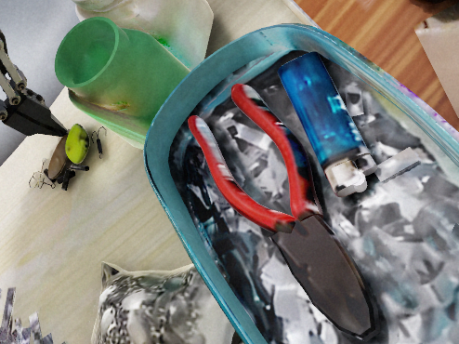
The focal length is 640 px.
(1) How wide do my fingers need to spread to hold the blue lighter at 339,157?
Options: 2.4 cm | 5.0 cm
Solution: 2.4 cm
(2) How much distance separates the camera from the red-handled pliers?
Options: 28.4 cm | 58.3 cm
Solution: 28.4 cm
